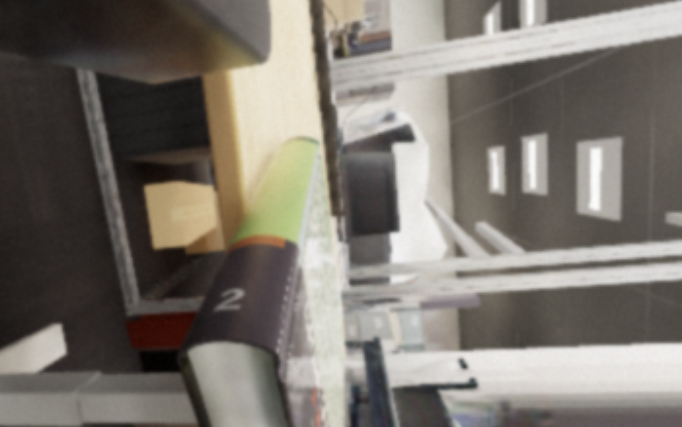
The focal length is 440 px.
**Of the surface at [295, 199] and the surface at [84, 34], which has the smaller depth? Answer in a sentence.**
The surface at [84, 34] is closer.

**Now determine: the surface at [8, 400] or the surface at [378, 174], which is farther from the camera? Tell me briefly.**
The surface at [378, 174], by depth.

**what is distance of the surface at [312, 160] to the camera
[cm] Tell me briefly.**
Estimated at 28.6cm.

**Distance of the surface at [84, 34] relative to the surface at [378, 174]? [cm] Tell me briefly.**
Roughly 150.4cm in a straight line.

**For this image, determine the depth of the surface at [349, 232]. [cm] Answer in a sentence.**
It's about 151.8cm away.

